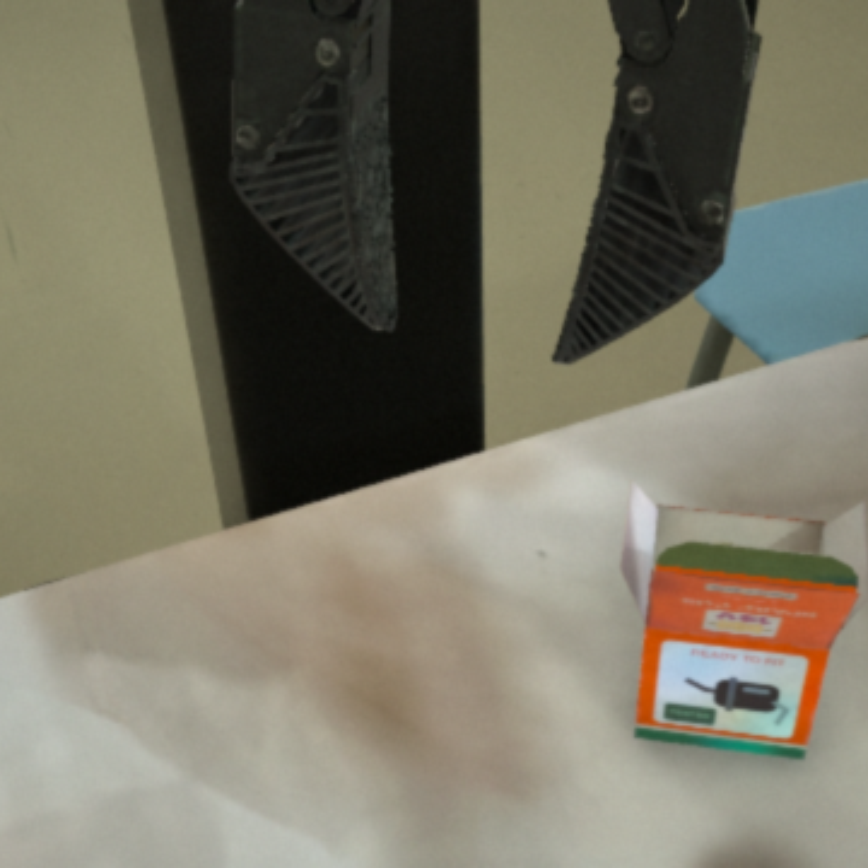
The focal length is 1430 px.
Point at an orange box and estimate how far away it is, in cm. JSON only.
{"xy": [751, 690], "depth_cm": 38.9}
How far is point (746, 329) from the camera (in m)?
1.11
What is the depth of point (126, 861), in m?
0.39
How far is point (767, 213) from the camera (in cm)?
122.3
